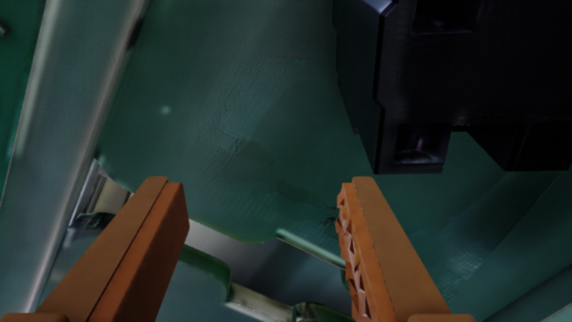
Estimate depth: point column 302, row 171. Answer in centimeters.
Somewhere near 26.2 centimeters.
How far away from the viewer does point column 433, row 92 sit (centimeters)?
About 9.8 centimeters from the camera.
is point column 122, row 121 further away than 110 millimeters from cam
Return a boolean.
True
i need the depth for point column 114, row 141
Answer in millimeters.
About 252 millimeters.
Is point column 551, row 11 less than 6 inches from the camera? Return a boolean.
True
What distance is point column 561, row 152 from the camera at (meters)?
Depth: 0.112 meters.
